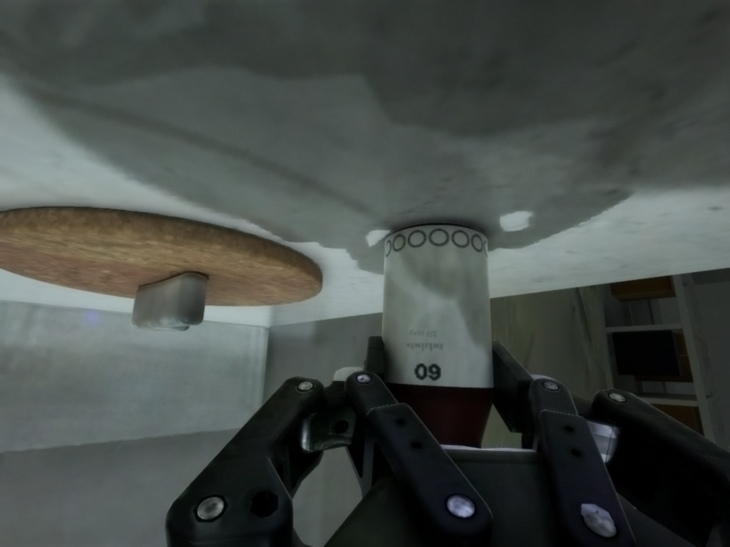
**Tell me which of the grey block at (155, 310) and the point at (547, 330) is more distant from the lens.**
the point at (547, 330)

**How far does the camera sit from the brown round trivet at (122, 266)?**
19.6 centimetres

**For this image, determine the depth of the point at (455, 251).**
14.9 centimetres

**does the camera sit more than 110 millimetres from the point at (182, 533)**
no

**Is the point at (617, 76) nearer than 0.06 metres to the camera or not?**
no

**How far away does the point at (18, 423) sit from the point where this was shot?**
37.3 centimetres

